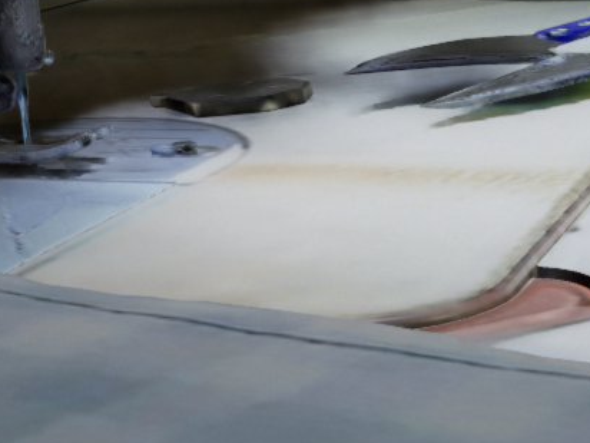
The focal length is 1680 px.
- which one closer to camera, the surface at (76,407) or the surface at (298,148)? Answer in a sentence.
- I'd say the surface at (76,407).
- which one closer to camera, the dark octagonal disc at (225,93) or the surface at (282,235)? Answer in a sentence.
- I'd say the surface at (282,235).
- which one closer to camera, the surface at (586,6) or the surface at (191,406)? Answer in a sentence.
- I'd say the surface at (191,406).
